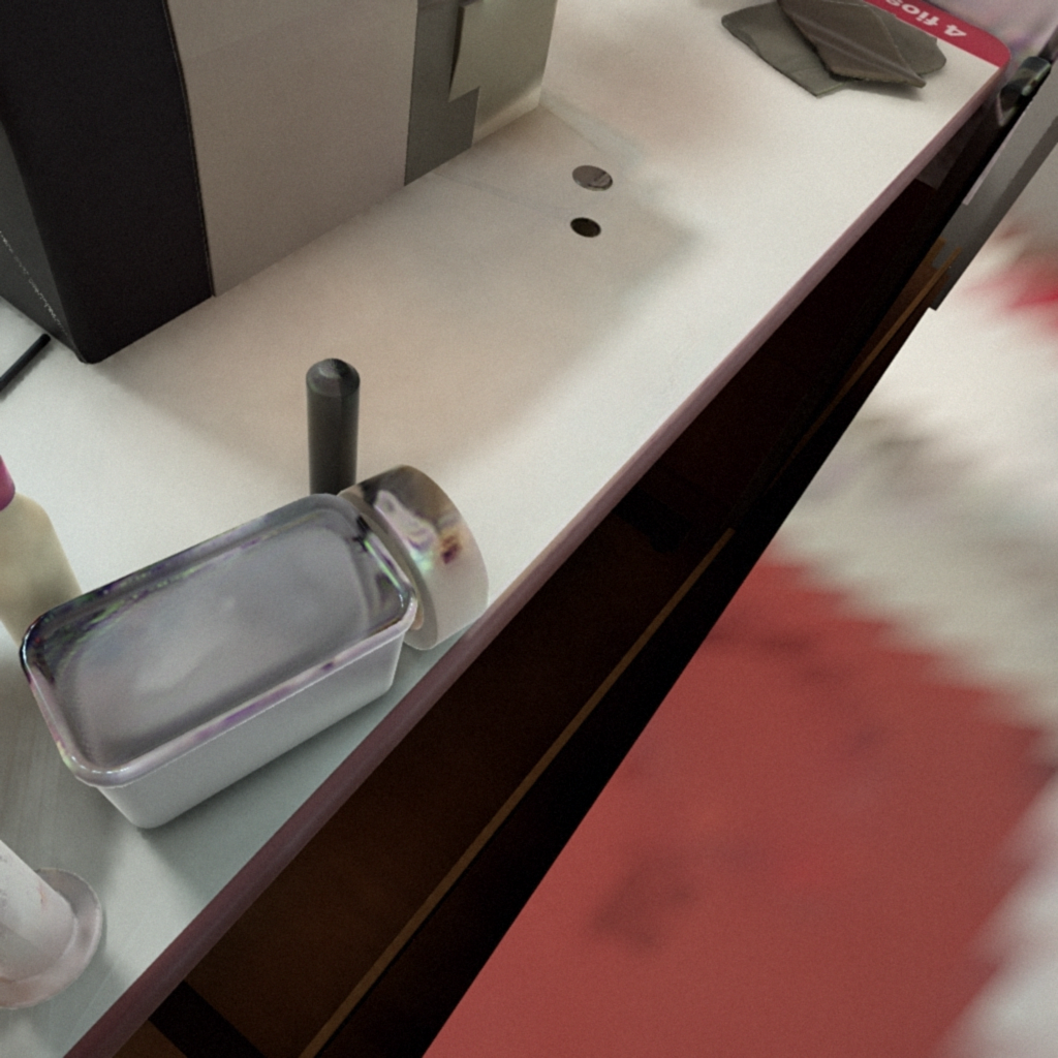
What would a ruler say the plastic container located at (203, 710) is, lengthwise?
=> At its longest, the plastic container located at (203, 710) measures roughly 115mm.
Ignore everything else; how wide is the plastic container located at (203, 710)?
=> The true width of the plastic container located at (203, 710) is 81mm.
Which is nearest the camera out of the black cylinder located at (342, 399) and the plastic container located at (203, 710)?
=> Looking at the black cylinder located at (342, 399) and the plastic container located at (203, 710), the camera sits closer to the plastic container.
